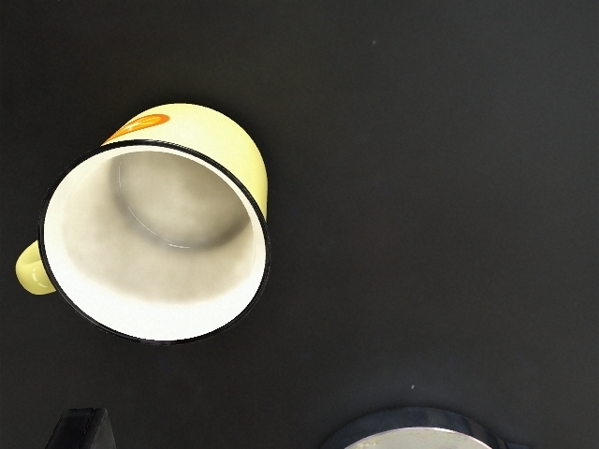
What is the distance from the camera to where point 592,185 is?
32.4cm

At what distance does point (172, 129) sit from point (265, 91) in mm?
69

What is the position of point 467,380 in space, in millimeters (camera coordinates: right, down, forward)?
(109, 101, 381)

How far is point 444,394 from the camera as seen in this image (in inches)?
15.18

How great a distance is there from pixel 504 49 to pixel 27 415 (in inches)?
14.50

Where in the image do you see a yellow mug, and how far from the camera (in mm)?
(167, 209), 320 mm

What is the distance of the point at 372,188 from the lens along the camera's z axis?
1.064 feet

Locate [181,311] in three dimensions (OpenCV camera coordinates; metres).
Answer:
(-0.055, 0.040, 0.274)

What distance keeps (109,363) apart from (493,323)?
0.24 m

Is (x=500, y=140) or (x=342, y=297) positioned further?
(x=342, y=297)

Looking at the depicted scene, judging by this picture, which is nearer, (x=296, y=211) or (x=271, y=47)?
(x=271, y=47)

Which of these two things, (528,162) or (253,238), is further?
(528,162)

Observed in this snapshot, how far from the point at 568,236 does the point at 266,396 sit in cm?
21.1

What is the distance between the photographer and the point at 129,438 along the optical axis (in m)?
0.40

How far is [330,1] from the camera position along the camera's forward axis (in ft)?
0.93

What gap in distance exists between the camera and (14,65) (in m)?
0.29

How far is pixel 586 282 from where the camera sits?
35.0 centimetres

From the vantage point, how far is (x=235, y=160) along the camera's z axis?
0.25m
